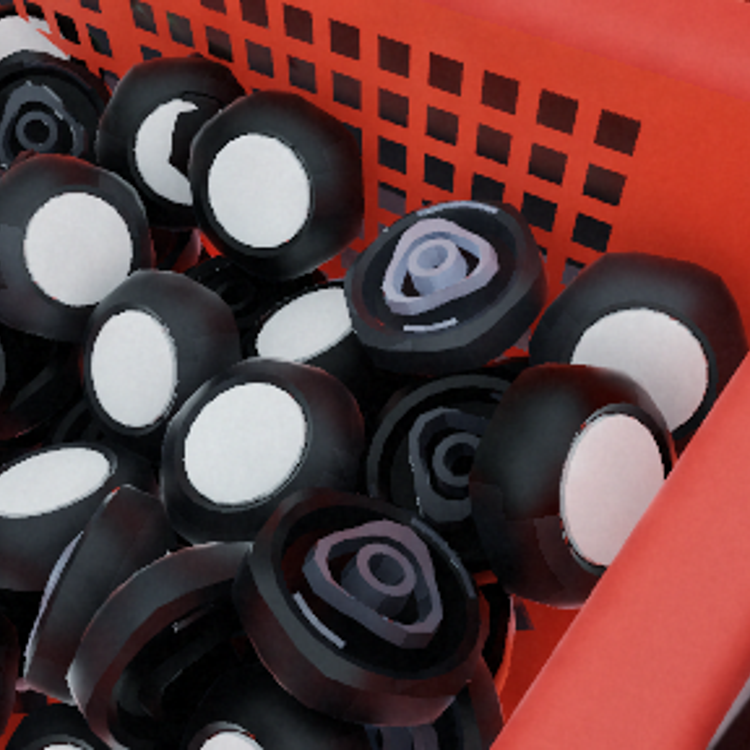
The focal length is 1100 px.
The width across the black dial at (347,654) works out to 2.9 cm.
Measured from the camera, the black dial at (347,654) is 11.8 cm away.
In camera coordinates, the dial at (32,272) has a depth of 17.3 cm.
